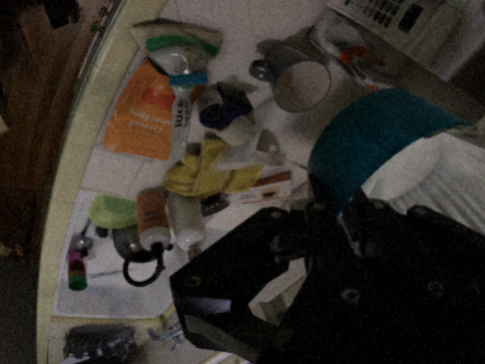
Prompt: up or down in the picture so the gripper points at the grey mug at (x=296, y=90)
Response: up

Prompt: Which way should you move, and how far in each direction, so you point directly at the point at (x=468, y=16) (mm)?
Response: 178 to the right, 146 up

Prompt: Estimate the left/right move needed to align the gripper with the point at (x=435, y=4). I need it in mm.
Response: 153 to the right

